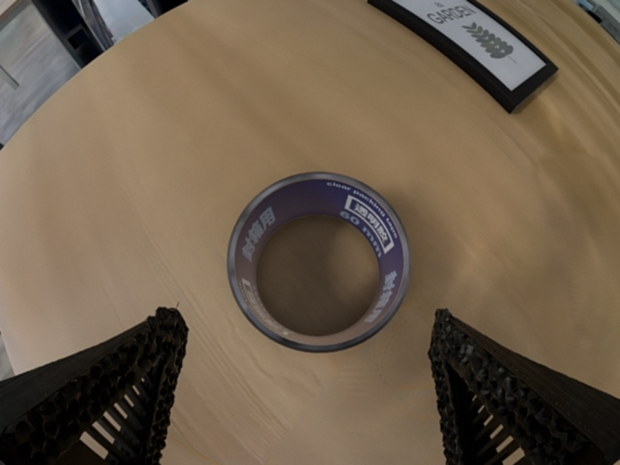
Q1. I need to know: is pixel (513, 32) over 4 inches from the camera?
A1. Yes

Q2. How far is pixel (293, 193) from where the picture was taken (inches)?
A2. Depth: 5.9 inches.

Q3. How far is pixel (146, 401) from where the picture was taken (inches)?
A3. Approximately 2.9 inches.

Q4. Where along the depth axis is pixel (161, 334), counting from the camera (inches)?
A4. It's about 3.2 inches away.

Q5. Camera-to-pixel (395, 225) range (inches)?
A5. It's about 5.2 inches away.

Q6. What's the camera's distance to pixel (148, 368) (inches)?
A6. It's 2.8 inches away.

Q7. What's the distance to pixel (438, 50) from the camera position (inches)?
A7. 9.4 inches or so.

